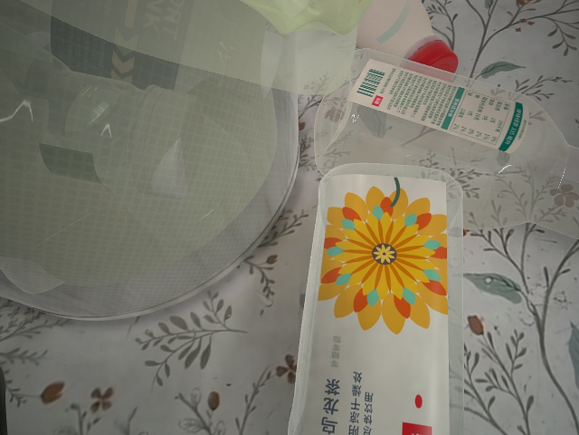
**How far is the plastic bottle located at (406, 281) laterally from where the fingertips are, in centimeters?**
right 3.8cm

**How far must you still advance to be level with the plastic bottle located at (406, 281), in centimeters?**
~9.0cm

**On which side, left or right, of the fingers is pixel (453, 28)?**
right

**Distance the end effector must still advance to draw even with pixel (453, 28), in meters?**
~0.252m

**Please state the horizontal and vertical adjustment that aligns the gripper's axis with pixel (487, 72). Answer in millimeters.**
right 124mm; up 100mm

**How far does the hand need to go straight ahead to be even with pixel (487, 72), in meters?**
~0.227m

